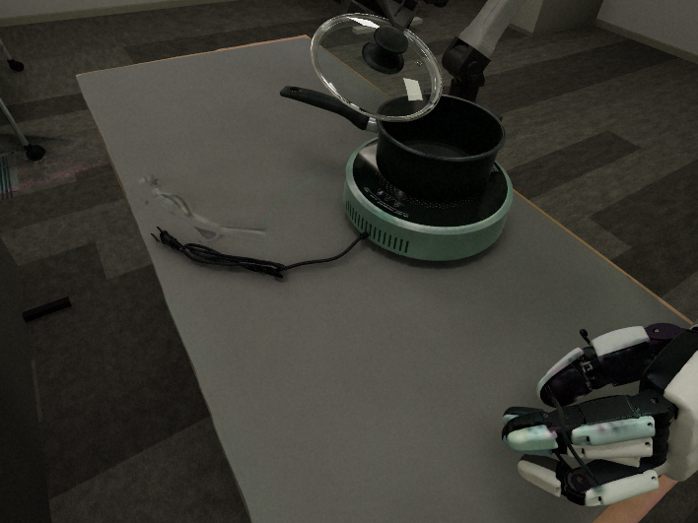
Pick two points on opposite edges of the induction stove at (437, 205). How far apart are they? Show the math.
Real size: about 23.6 cm
Endpoints: (344, 187), (505, 219)
Size in the image = sqrt((505 - 344)^2 + (219 - 187)^2) = 164 px
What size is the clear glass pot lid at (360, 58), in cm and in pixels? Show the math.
Real size: about 19.3 cm
Endpoints: (313, 35), (439, 98)
Size in the image = sqrt((439 - 313)^2 + (98 - 35)^2) = 141 px
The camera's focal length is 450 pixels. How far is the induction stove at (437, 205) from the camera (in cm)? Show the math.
Distance from the camera = focal length * real size / size in the image = 450 * 23.6 / 164 = 64.8 cm
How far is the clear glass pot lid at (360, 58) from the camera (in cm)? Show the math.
Distance from the camera = focal length * real size / size in the image = 450 * 19.3 / 141 = 61.6 cm
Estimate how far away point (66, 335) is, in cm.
139.3
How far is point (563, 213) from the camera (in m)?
2.000
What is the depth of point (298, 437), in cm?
46.8
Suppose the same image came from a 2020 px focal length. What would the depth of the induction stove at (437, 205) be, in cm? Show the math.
Distance from the camera = focal length * real size / size in the image = 2020 * 23.6 / 164 = 290.7 cm
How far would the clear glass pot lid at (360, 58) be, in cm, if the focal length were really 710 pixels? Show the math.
Distance from the camera = focal length * real size / size in the image = 710 * 19.3 / 141 = 97.2 cm
